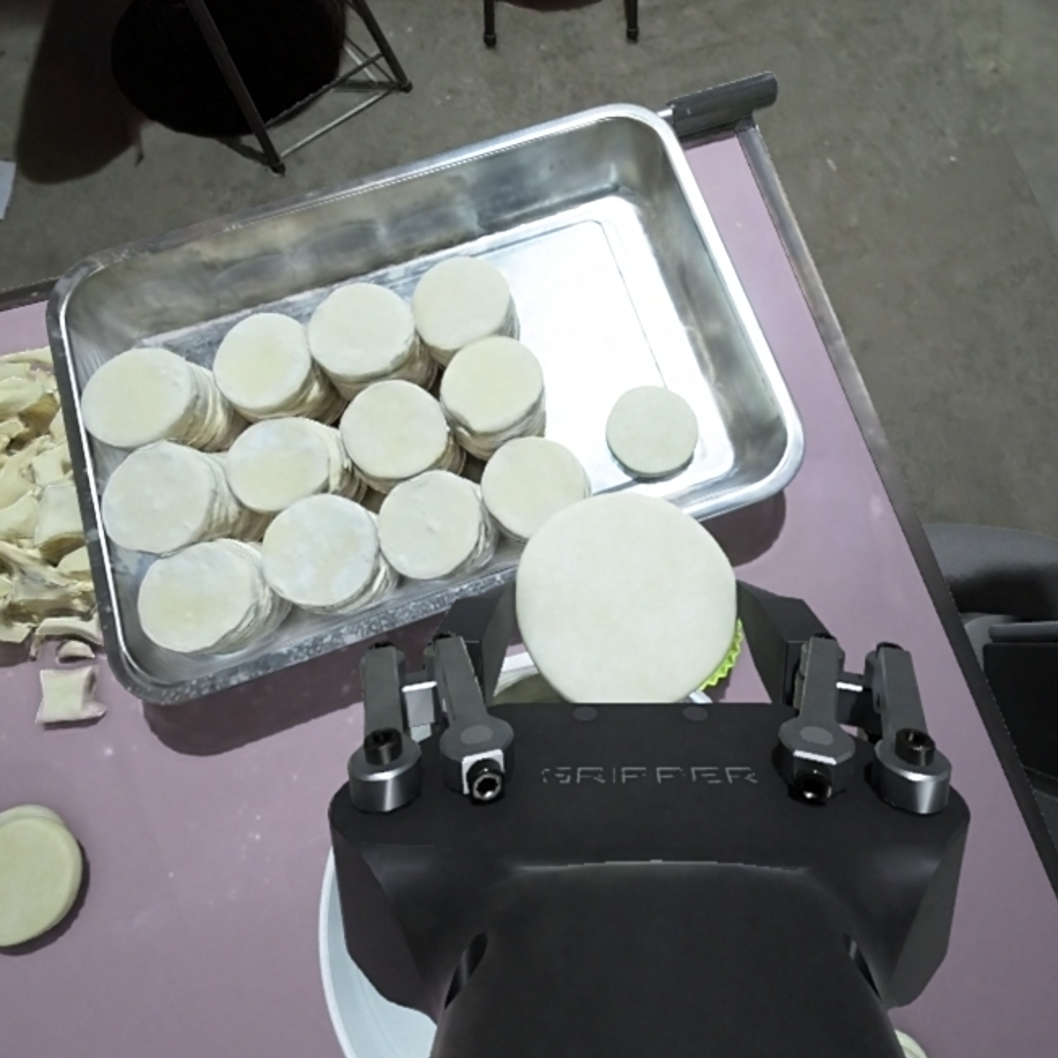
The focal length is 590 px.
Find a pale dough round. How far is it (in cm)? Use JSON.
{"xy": [670, 591], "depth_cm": 19.3}
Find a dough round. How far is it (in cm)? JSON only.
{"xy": [494, 367], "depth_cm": 40.6}
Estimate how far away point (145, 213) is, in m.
1.31
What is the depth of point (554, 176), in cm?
48.7
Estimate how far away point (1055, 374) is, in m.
1.34
